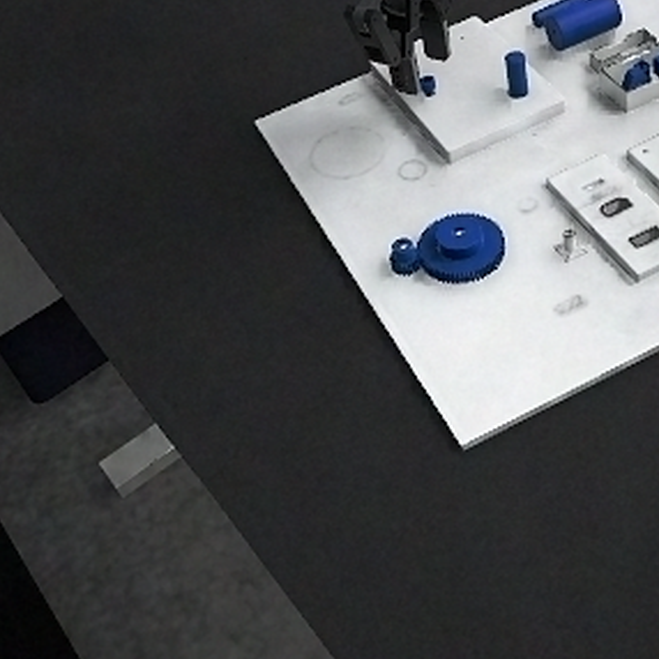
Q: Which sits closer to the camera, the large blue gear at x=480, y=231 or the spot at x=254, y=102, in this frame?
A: large blue gear at x=480, y=231
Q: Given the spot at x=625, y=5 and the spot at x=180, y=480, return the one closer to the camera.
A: spot at x=625, y=5
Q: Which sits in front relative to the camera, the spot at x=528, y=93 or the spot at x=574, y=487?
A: spot at x=574, y=487
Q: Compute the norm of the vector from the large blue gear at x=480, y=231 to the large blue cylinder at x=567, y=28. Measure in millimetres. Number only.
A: 238
